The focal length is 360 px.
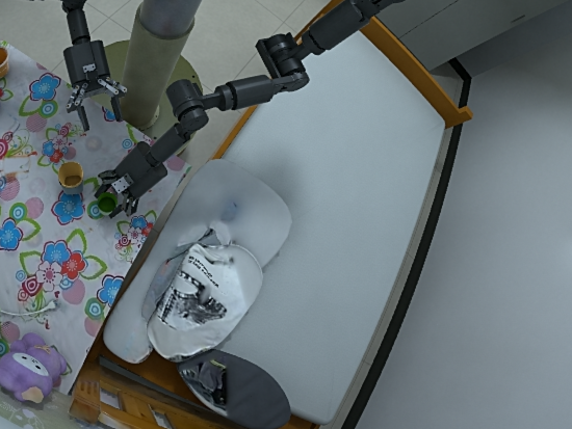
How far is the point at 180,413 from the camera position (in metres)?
1.05

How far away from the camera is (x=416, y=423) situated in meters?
1.59

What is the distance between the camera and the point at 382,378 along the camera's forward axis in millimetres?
1996

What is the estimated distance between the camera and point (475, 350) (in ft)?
5.28

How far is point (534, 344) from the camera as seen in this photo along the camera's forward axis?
4.433ft

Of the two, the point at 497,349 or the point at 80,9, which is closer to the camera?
the point at 80,9

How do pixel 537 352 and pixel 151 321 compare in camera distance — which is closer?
pixel 151 321

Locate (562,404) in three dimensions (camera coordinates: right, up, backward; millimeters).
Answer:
(1171, -773, -1055)

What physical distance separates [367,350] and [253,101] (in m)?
1.85

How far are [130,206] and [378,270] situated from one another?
1.11 meters

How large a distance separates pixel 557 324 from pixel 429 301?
2.896 ft

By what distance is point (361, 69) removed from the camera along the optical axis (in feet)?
5.61

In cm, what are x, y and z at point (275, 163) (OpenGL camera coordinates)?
(-4.1, 19.5, -137.4)

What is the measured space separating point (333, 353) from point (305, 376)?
0.15 meters

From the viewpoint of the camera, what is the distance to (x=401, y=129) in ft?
5.84

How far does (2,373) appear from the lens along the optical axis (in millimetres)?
520

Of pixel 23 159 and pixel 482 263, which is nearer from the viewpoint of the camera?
pixel 23 159

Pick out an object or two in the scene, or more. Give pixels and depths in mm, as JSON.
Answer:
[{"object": "dark teal cup", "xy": [71, 180], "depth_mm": 827}, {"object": "white printed cloth", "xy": [195, 319], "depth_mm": 1047}, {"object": "purple plush rabbit", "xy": [30, 381], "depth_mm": 563}]
